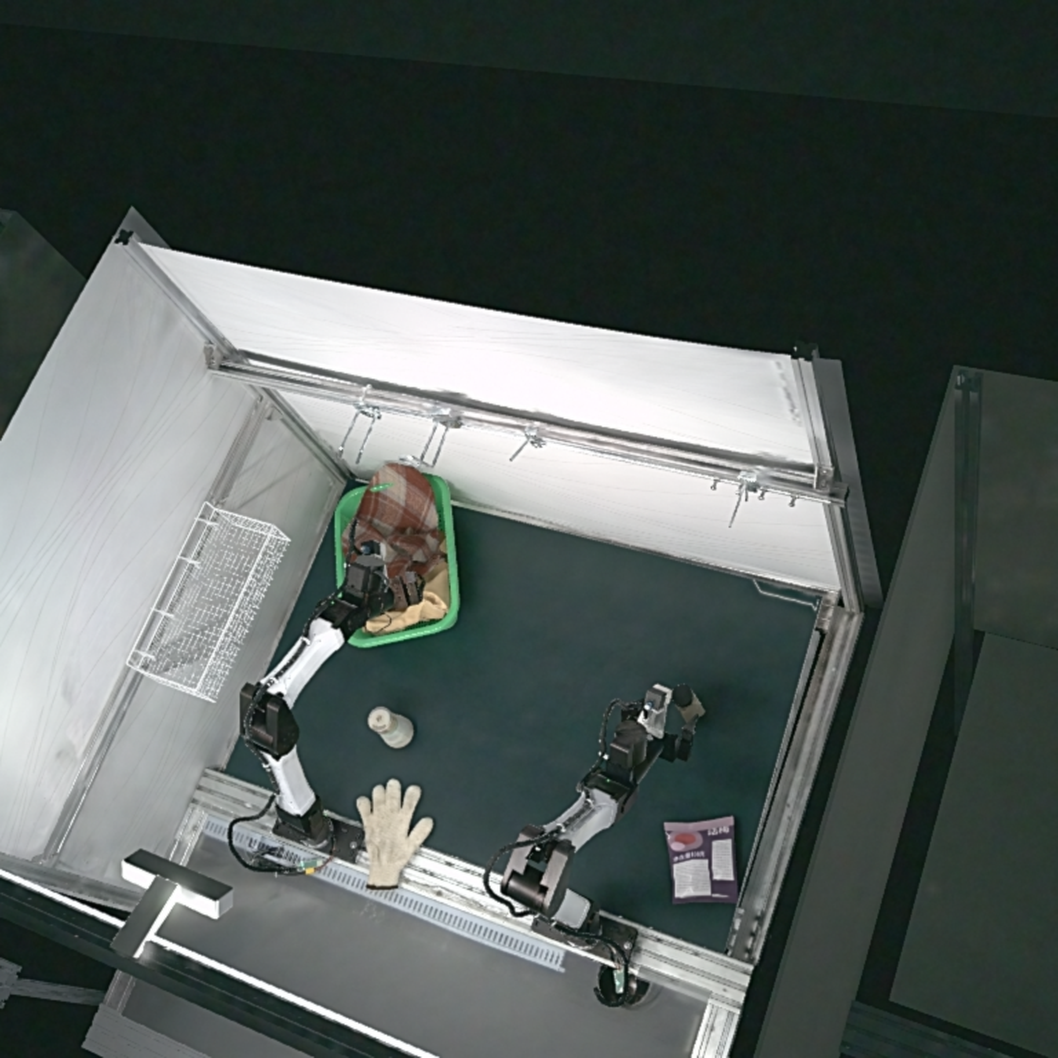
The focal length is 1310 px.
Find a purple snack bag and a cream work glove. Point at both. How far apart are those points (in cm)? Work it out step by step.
Purple snack bag: pixel (690, 875), depth ~ 243.3 cm
Cream work glove: pixel (380, 824), depth ~ 266.8 cm
Offset in the image plane ~ 60.4 cm
Depth offset = 266.8 - 243.3 = 23.5 cm
Straight-line distance = sqrt(offset in the image plane**2 + depth offset**2) = sqrt(60.4**2 + 23.5**2) = 64.8 cm
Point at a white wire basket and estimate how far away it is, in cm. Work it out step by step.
Location: (164, 681)
Edge pixels: (168, 685), (247, 516)
Span in the image = sqrt((247 - 168)**2 + (685 - 516)**2) = 187 px
Real span ~ 37.2 cm
Distance = focal length * real span / span in the image = 1310 * 37.2 / 187 = 260.6 cm
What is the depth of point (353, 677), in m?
2.839
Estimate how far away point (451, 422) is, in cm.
232.0
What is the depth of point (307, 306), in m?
2.222
